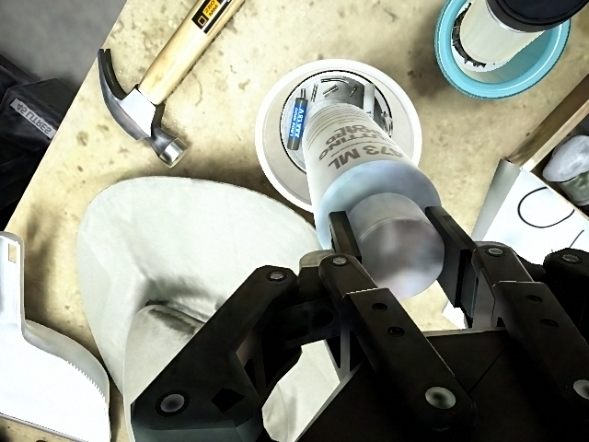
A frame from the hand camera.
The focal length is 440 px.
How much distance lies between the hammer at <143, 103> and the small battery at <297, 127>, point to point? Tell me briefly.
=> They're about 5.2 inches apart.
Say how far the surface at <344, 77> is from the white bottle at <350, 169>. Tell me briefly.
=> That's roughly 8.5 inches.
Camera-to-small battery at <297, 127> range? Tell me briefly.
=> Depth: 14.7 inches.
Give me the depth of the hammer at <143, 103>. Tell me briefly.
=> 14.7 inches or so.
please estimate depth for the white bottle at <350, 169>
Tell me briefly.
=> Estimated at 6.8 inches.
